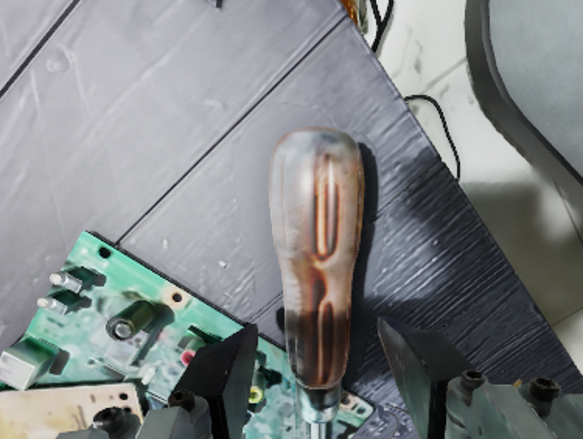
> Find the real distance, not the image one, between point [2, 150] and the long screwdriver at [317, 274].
5.0 inches.
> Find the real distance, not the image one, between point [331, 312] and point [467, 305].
2.8 inches.
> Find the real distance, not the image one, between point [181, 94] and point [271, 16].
1.6 inches.
